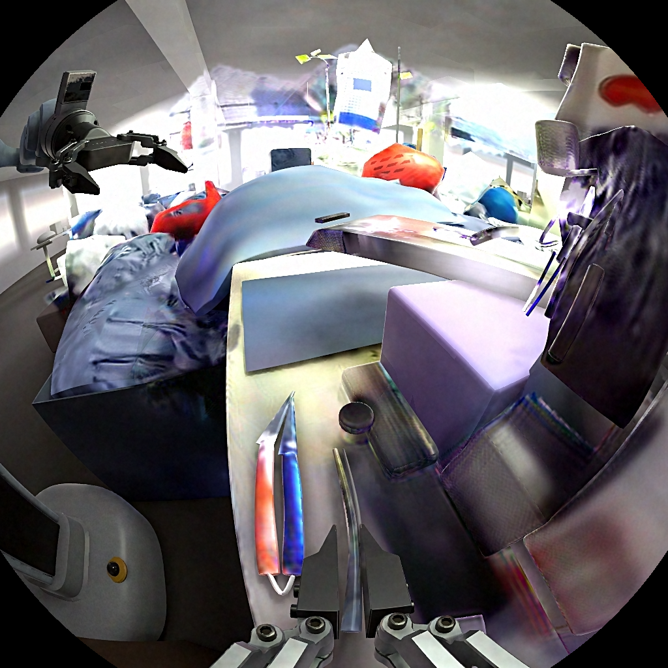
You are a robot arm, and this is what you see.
Tell me if the tweezers at (352,610) is farther away than the thread snips at (288,471). Return a boolean.
Answer: false
How far from the camera would you say pixel (509,432) is?
Answer: In camera coordinates, pixel (509,432) has a depth of 10.3 cm.
With pixel (454,435) as zero, what's the depth of pixel (126,278)?
Answer: The front-to-back separation from pixel (454,435) back to pixel (126,278) is 54.4 cm.
depth from camera for pixel (442,327)
Answer: The camera sees pixel (442,327) at a depth of 13.6 cm.
Quick one: pixel (182,330) or pixel (483,185), which is farther out from the camera?
Answer: Comparing pixel (483,185) with pixel (182,330), the object at greater depth is pixel (483,185).
depth of pixel (122,313)
Answer: Pixel (122,313) lies at roughly 57.9 cm from the camera.
